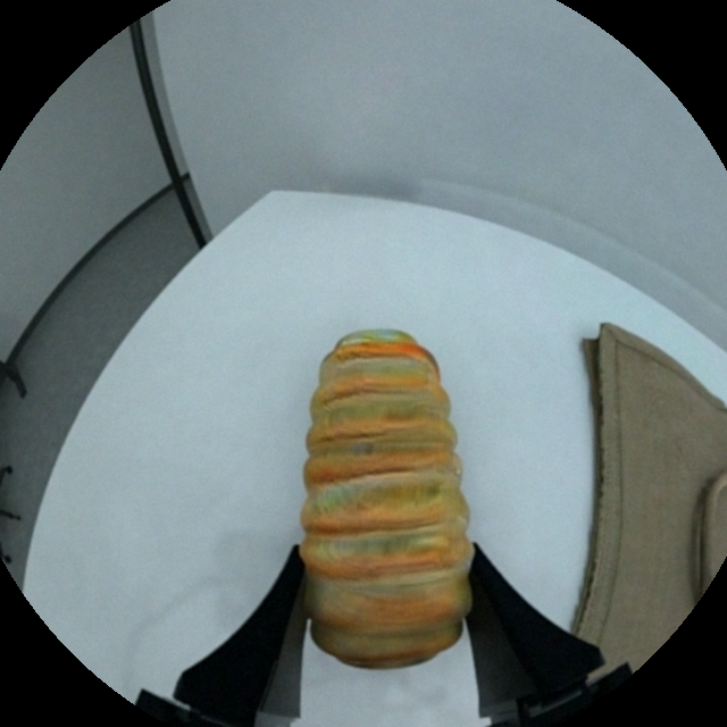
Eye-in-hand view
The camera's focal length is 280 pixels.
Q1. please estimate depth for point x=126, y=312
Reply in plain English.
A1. Somewhere near 1.272 m.

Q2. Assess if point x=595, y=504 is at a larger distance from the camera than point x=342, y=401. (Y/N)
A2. Y

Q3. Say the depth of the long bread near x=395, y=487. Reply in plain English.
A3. 0.089 m from the camera.

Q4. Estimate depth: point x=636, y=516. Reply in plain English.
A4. The camera is 0.113 m from point x=636, y=516.

